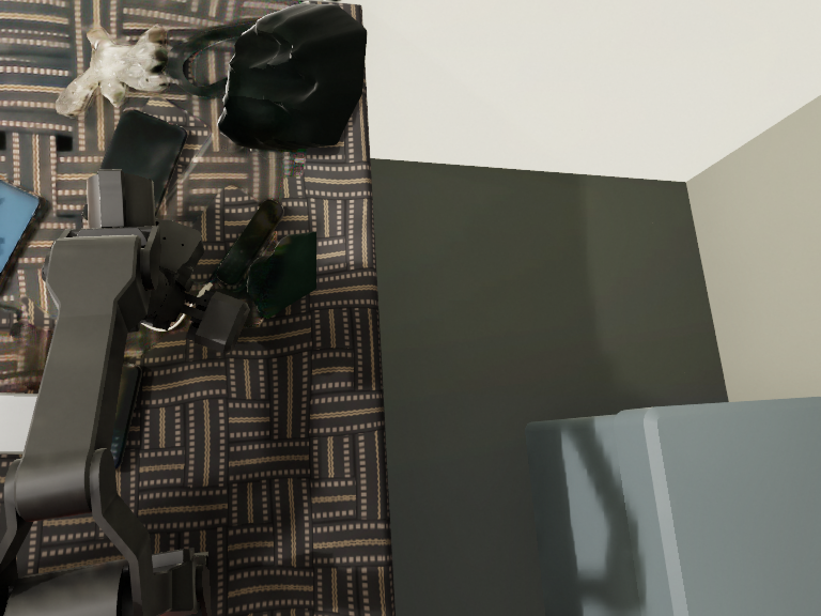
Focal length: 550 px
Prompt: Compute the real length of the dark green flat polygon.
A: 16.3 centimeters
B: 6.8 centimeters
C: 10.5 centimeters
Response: C

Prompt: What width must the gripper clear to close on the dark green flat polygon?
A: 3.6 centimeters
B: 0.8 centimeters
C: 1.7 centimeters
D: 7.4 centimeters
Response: D

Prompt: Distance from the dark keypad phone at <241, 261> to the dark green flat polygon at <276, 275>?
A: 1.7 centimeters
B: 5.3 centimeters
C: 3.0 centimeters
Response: B

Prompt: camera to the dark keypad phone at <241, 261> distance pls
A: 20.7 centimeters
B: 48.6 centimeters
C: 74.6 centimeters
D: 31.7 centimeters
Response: C

